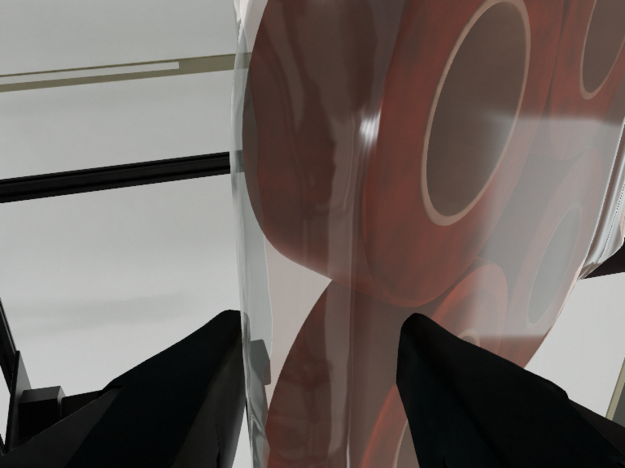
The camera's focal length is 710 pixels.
What's the distance from my viewpoint to point (x=236, y=335)?
A: 56 mm B: 97 mm
B
What is the depth value of point (x=124, y=170)?
A: 193 mm B: 1606 mm C: 792 mm D: 391 mm
C
Measure point (x=124, y=170) to point (x=18, y=405), straight line.
A: 90 mm B: 166 mm C: 48 mm D: 309 mm
D
Tell me how far into the scene point (x=430, y=325) sits, measured from the camera.
A: 99 mm B: 51 mm C: 26 mm D: 13 mm
A
For the log: distance between point (x=179, y=442) and point (x=172, y=73)?
A: 2022 mm B: 920 mm
B
Quick check: how far is point (x=614, y=399) from point (x=430, y=325)?
A: 3144 mm B: 1699 mm C: 5818 mm
B
Is point (x=172, y=73) farther from the camera than point (x=179, y=442), or is it the other way around?
A: point (x=172, y=73) B: point (x=179, y=442)
A
